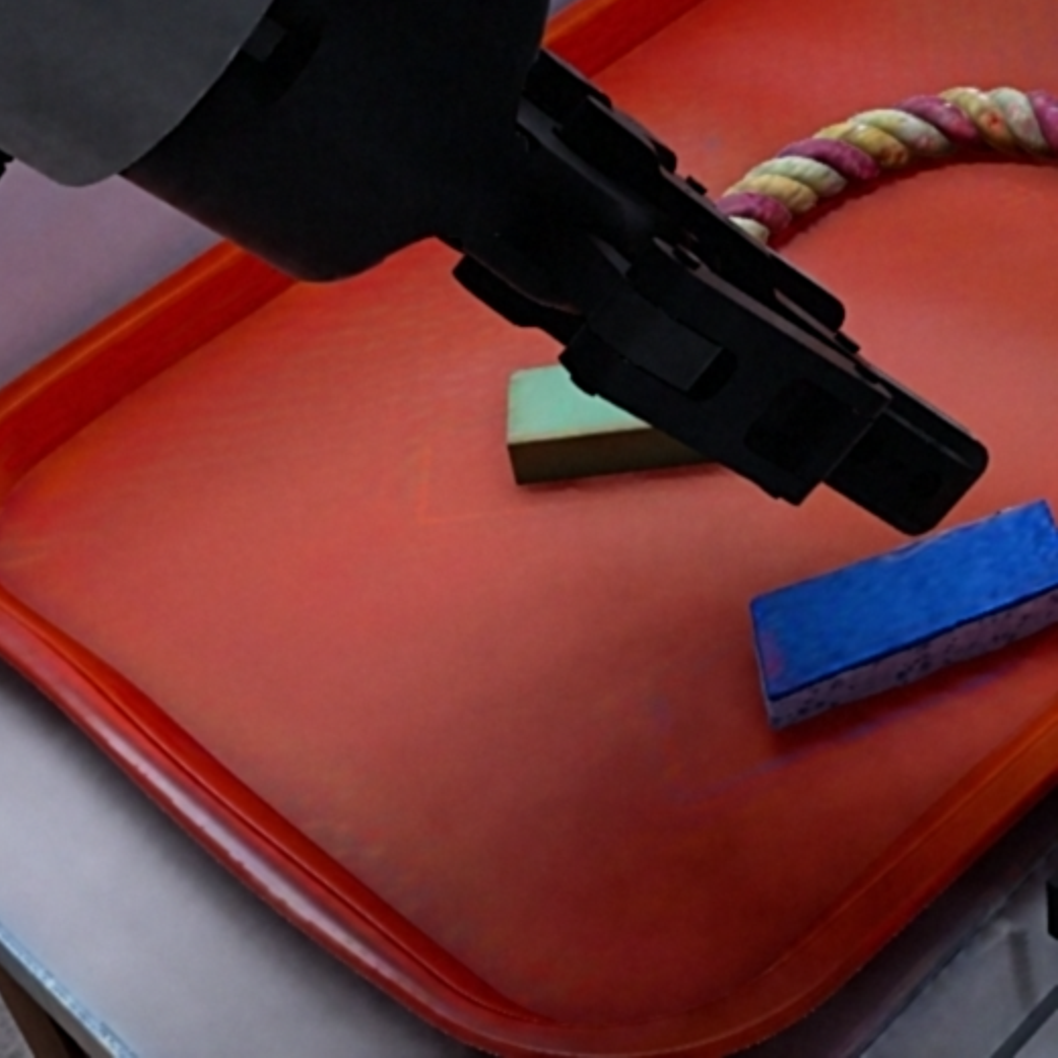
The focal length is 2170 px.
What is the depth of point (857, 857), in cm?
43.2
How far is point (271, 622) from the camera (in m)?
0.53
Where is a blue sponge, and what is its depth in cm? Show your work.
Position in the image: (864, 624)
Edges: (887, 552), (929, 673)
Size in the image = sqrt((929 - 887)^2 + (673 - 552)^2) = 128 px
True size: about 2.8 cm
Distance from the camera = focal length * true size / size in the image = 2170 * 2.8 / 128 = 47.5 cm
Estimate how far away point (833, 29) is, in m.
0.66
